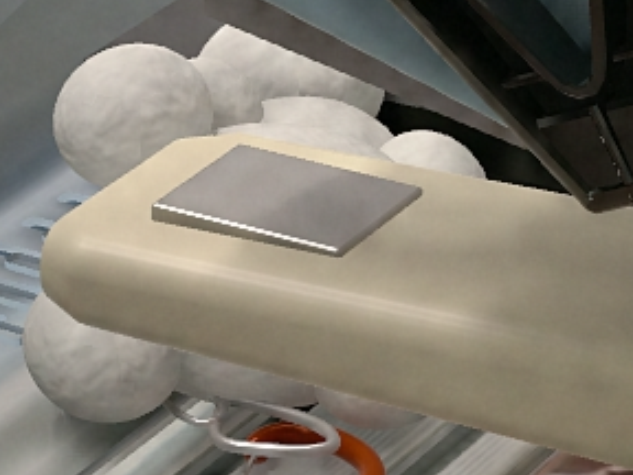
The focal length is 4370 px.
(1) Please report the distance between the lens and the spot at <515, 421>. Use centimeters.
Solution: approximately 45.9 cm
(2) Roughly how much farther back than the spot at <236, 269> is the spot at <308, 128>? Use centimeters.
Solution: approximately 25.9 cm
(3) How long would a straight line from the spot at <348, 278> to the spot at <236, 269> be? Use centimeters.
Solution: approximately 1.3 cm
(4) The spot at <203, 313> is how far from the camera? Use centimeters.
Solution: approximately 47.3 cm
(5) How far into the scene is the spot at <348, 278>, counting from the camera? Use centimeters.
Solution: approximately 46.9 cm
(6) How far off is the spot at <297, 23> from whoever took this picture? Use centimeters.
Solution: approximately 46.8 cm
